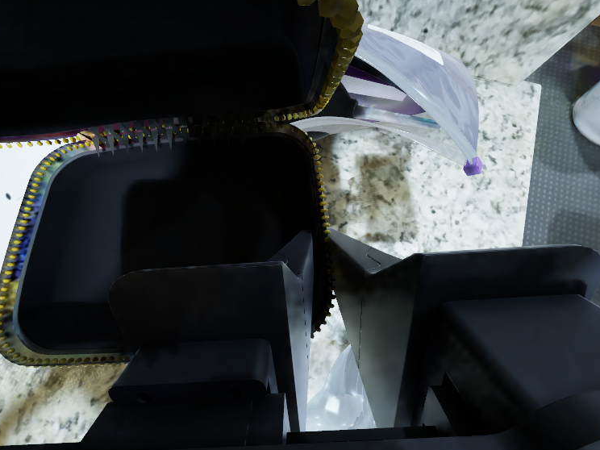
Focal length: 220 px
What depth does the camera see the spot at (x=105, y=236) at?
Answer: From the viewpoint of this photo, the spot at (x=105, y=236) is 4.9 inches away.
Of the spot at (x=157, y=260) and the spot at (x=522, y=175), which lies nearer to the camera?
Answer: For the spot at (x=157, y=260) versus the spot at (x=522, y=175), closer to the camera is the spot at (x=157, y=260).
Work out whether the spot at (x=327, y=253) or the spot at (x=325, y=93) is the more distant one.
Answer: Between the spot at (x=327, y=253) and the spot at (x=325, y=93), the more distant from the lens is the spot at (x=327, y=253).
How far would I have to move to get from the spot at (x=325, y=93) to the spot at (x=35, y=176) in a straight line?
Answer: The direct distance between the spot at (x=325, y=93) and the spot at (x=35, y=176) works out to 5.6 inches.
